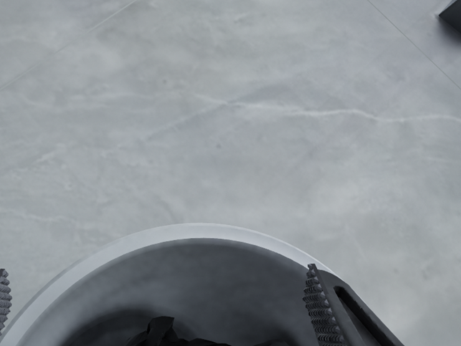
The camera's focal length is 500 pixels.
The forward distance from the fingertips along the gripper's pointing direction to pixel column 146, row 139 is 388mm.
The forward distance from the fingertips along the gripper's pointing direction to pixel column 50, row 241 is 294mm.
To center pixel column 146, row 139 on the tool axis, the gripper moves 10mm left and 123mm down.
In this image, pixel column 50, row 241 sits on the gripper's left.
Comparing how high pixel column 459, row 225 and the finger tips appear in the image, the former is higher.
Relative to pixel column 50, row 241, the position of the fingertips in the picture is lower.
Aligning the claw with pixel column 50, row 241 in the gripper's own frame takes 100mm left and 188mm down.
